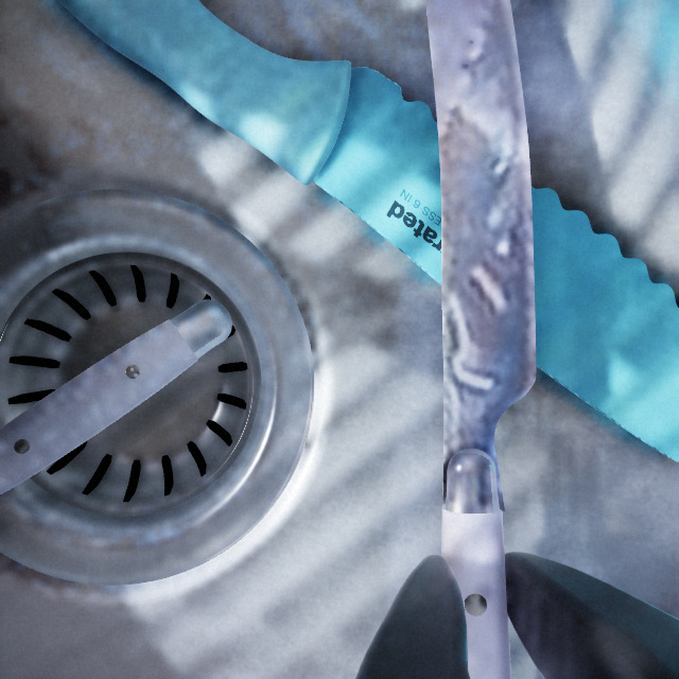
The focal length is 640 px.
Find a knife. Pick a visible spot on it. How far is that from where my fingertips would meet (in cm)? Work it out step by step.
Where the fingertips would meet: at (471, 576), depth ~ 14.9 cm
Knife: at (500, 318), depth ~ 14.4 cm
Ahead = object depth - fingertip depth = 14.4 - 14.9 = -0.5 cm
Right of the fingertips ~ 0.5 cm
Down from the fingertips ~ -6.0 cm
Total distance = sqrt(ahead**2 + right**2 + down**2) = sqrt((-0.5)**2 + 0.5**2 + (-6.0)**2) = 6.0 cm
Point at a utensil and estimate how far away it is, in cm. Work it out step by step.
Pixel: (47, 440)
Edges: (90, 367), (123, 415)
Apparent size = sqrt((123 - 90)**2 + (415 - 367)**2) = 58 px
Physical size ~ 1.7 cm
Depth = focal length * physical size / apparent size = 640 * 1.7 / 58 = 18.8 cm
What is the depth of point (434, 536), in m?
0.184
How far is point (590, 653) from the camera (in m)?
0.106
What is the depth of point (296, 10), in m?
0.179
